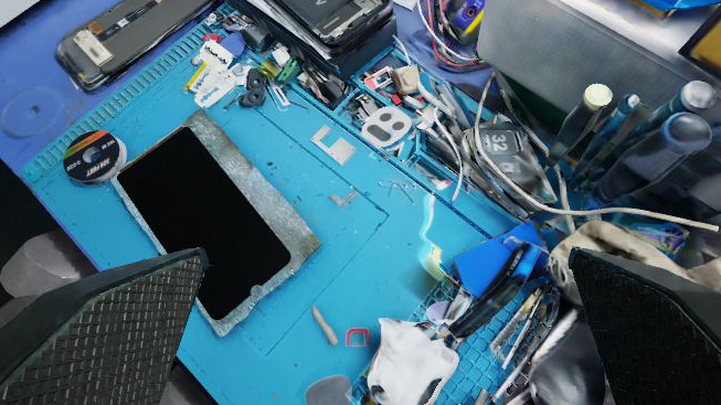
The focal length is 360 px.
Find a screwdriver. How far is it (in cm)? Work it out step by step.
Location: (622, 178)
Endpoints: (629, 148), (654, 183)
Size in pixels = √((654 − 629)² + (183 − 148)²) = 43 px
True size ≈ 2.2 cm
Depth = focal length × true size / size in pixels = 360 × 2.2 / 43 = 18.4 cm
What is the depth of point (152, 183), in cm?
30.5
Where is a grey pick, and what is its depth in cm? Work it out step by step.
Location: (327, 402)
Endpoints: (304, 401), (350, 401)
Size in pixels = 350 − 304 = 46 px
True size ≈ 3.3 cm
Depth = focal length × true size / size in pixels = 360 × 3.3 / 46 = 25.8 cm
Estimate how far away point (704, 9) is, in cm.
18.7
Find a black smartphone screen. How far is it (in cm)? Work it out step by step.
Location: (211, 203)
Endpoints: (164, 249), (239, 189)
Size in pixels = √((239 − 164)² + (249 − 189)²) = 96 px
True size ≈ 7.3 cm
Depth = focal length × true size / size in pixels = 360 × 7.3 / 96 = 27.4 cm
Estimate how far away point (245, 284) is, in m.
0.273
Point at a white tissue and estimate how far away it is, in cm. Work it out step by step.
Location: (413, 375)
Endpoints: (370, 364), (448, 380)
Size in pixels = √((448 − 370)² + (380 − 364)²) = 80 px
True size ≈ 5.3 cm
Depth = focal length × true size / size in pixels = 360 × 5.3 / 80 = 23.9 cm
